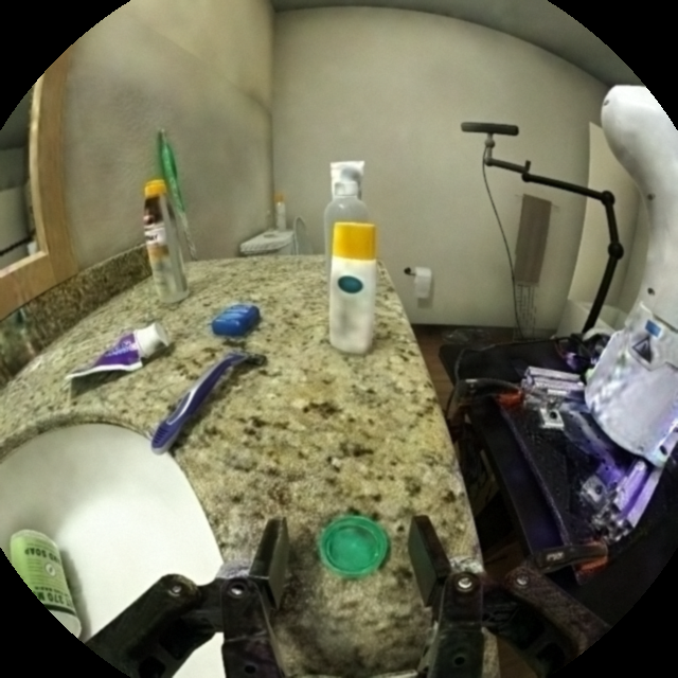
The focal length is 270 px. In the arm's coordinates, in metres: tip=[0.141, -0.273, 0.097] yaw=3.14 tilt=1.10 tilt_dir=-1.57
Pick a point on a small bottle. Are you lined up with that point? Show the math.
Small bottle: at (346, 336)
Spot straight below the gripper: (348, 538)
Offset right in the picture ≈ 0.003 m
Offset up in the picture ≈ 0.167 m
Picture right, in the arm's axes = (cos(yaw), sin(yaw)) = (cos(3.14), sin(3.14)) = (-1.000, 0.002)
Picture up, in the arm's axes = (-sin(yaw), cos(yaw)) = (-0.002, -1.000)
Move = offset right × picture right + offset up × picture up = 0.003 × (-1.000, 0.002) + 0.167 × (-0.002, -1.000) = (-0.003, -0.167) m
New position = tip + move = (0.141, -0.273) + (-0.003, -0.167) = (0.138, -0.440) m
Distance to move = √((-0.003)² + (-0.167)²) = 0.167 m
Lined up (within 0.02 m)? 0.167 ≥ 0.02, so no
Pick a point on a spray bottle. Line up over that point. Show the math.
Spray bottle: at (167, 286)
Spot straight below the gripper: (348, 538)
Offset right in the picture ≈ -0.266 m
Offset up in the picture ≈ 0.307 m
Picture right, in the arm's axes = (cos(yaw), sin(yaw)) = (cos(3.14), sin(3.14)) = (-1.000, 0.002)
Picture up, in the arm's axes = (-sin(yaw), cos(yaw)) = (-0.002, -1.000)
Move = offset right × picture right + offset up × picture up = -0.266 × (-1.000, 0.002) + 0.307 × (-0.002, -1.000) = (0.265, -0.308) m
New position = tip + move = (0.141, -0.273) + (0.265, -0.308) = (0.406, -0.581) m
Distance to move = √(0.265² + (-0.308)²) = 0.406 m
Lined up before moving (within 0.02 m)? 0.406 ≥ 0.02, so no
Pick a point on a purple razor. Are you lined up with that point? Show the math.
Purple razor: at (168, 435)
Spot straight below the gripper: (348, 538)
Offset right in the picture ≈ -0.116 m
Offset up in the picture ≈ 0.051 m
Picture right, in the arm's axes = (cos(yaw), sin(yaw)) = (cos(3.14), sin(3.14)) = (-1.000, 0.002)
Picture up, in the arm's axes = (-sin(yaw), cos(yaw)) = (-0.002, -1.000)
Move = offset right × picture right + offset up × picture up = -0.116 × (-1.000, 0.002) + 0.051 × (-0.002, -1.000) = (0.116, -0.051) m
New position = tip + move = (0.141, -0.273) + (0.116, -0.051) = (0.257, -0.324) m
Distance to move = √(0.116² + (-0.051)²) = 0.127 m
Lined up (within 0.02 m)? 0.127 ≥ 0.02, so no
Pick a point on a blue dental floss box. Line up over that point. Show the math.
Blue dental floss box: at (236, 324)
Spot straight below the gripper: (348, 538)
Offset right in the picture ≈ -0.111 m
Offset up in the picture ≈ 0.198 m
Picture right, in the arm's axes = (cos(yaw), sin(yaw)) = (cos(3.14), sin(3.14)) = (-1.000, 0.002)
Picture up, in the arm's axes = (-sin(yaw), cos(yaw)) = (-0.002, -1.000)
Move = offset right × picture right + offset up × picture up = -0.111 × (-1.000, 0.002) + 0.198 × (-0.002, -1.000) = (0.111, -0.198) m
New position = tip + move = (0.141, -0.273) + (0.111, -0.198) = (0.252, -0.471) m
Distance to move = √(0.111² + (-0.198)²) = 0.227 m
Lined up before moving (within 0.02 m)? 0.227 ≥ 0.02, so no
